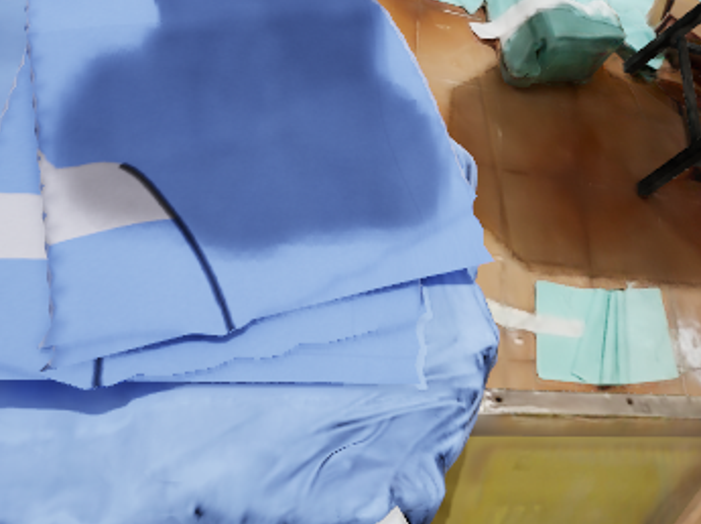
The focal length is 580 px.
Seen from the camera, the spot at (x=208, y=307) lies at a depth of 448 millimeters.
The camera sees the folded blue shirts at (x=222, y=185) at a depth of 476 millimeters.
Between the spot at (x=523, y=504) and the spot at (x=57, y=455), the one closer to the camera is the spot at (x=57, y=455).
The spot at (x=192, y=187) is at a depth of 472 millimeters.
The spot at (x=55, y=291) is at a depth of 446 millimeters.
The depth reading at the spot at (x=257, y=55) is 506 millimeters.
